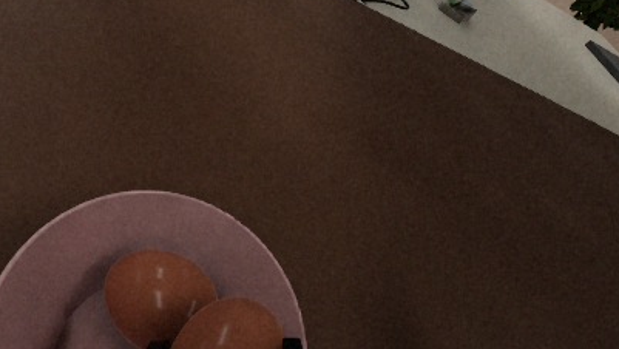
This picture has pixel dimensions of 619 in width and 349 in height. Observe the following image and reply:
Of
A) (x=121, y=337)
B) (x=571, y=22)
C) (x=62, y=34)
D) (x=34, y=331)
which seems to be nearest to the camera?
(x=34, y=331)

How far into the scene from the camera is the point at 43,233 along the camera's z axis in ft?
0.48

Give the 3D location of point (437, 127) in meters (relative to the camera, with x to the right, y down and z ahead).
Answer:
(0.136, -0.052, 0.475)

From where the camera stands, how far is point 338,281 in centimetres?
27.2

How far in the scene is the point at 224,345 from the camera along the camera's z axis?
0.437ft

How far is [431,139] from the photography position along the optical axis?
45.0 cm

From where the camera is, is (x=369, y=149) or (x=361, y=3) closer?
(x=369, y=149)

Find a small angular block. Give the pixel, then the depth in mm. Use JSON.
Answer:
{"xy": [459, 13], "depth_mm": 758}

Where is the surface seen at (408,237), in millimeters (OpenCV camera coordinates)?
(73, 47, 335)

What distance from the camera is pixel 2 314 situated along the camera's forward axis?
0.434ft

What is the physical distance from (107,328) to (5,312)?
0.05 metres

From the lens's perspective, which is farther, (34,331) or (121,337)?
(121,337)

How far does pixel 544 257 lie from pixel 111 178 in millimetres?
388

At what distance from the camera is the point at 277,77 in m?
0.37

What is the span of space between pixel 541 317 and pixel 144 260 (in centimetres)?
32.5

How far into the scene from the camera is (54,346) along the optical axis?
0.536 ft

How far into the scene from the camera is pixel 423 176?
0.40 m

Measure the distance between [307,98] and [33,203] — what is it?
0.794 feet
